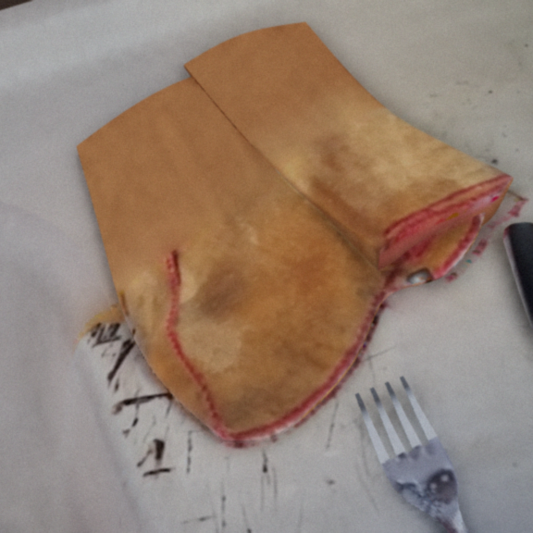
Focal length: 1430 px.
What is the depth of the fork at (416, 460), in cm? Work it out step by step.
Actual span ≈ 2.2 cm
Edges: (387, 477), (443, 446)
Apparent span = √((443 − 387)² + (477 − 446)²) = 64 px
Distance from the camera = focal length × actual span / apparent span = 1430 × 2.2 / 64 = 49.2 cm
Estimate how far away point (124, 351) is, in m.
0.51
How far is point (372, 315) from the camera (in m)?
0.50
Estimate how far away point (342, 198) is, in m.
0.52
